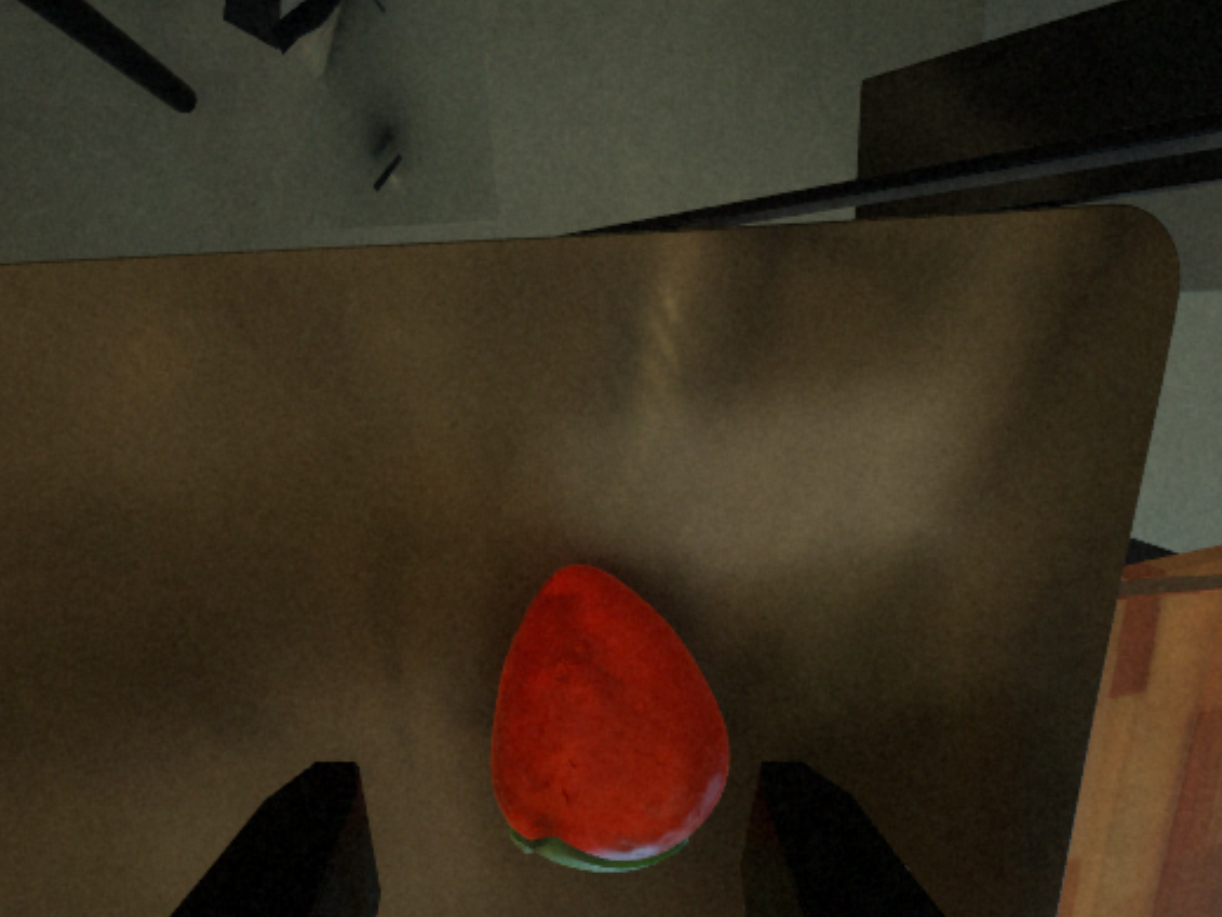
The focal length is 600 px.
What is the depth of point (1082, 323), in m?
0.117
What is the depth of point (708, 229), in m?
0.102
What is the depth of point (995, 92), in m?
0.113
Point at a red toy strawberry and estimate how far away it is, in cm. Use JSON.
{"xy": [630, 765], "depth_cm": 8.3}
